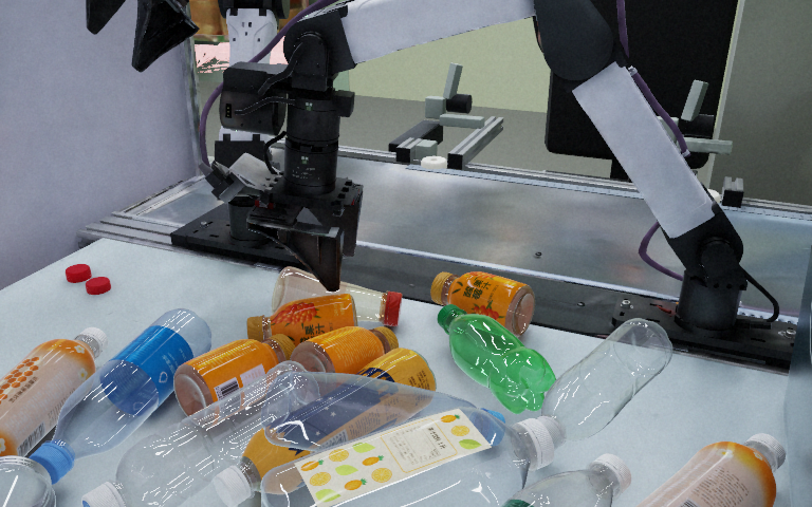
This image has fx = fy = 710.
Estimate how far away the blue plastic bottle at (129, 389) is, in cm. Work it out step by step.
Real span ≈ 6.3 cm
Endpoints: (104, 364), (152, 411)
Apparent span = √((152 - 104)² + (411 - 364)²) = 67 px
Depth = focal length · real span / apparent span = 710 · 6.3 / 67 = 66.8 cm
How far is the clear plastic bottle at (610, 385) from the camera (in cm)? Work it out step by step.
Real span ≈ 5.7 cm
Endpoints: (584, 357), (627, 403)
Apparent span = √((627 - 584)² + (403 - 357)²) = 63 px
Depth = focal length · real span / apparent span = 710 · 5.7 / 63 = 64.2 cm
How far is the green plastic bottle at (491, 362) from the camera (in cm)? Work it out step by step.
Real span ≈ 6.2 cm
Endpoints: (475, 381), (515, 335)
Apparent span = √((515 - 475)² + (381 - 335)²) = 61 px
Depth = focal length · real span / apparent span = 710 · 6.2 / 61 = 72.2 cm
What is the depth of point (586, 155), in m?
2.123
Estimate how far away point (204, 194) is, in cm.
125.7
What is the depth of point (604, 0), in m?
1.925
